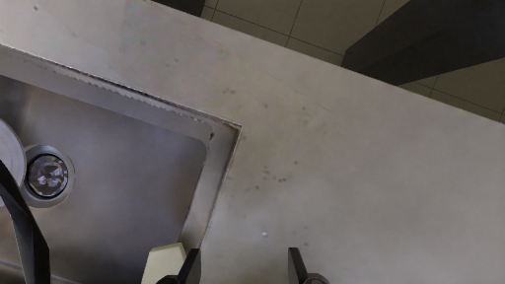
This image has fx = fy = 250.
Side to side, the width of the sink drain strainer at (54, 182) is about 0.070 m.
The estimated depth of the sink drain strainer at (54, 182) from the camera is 0.442 m.
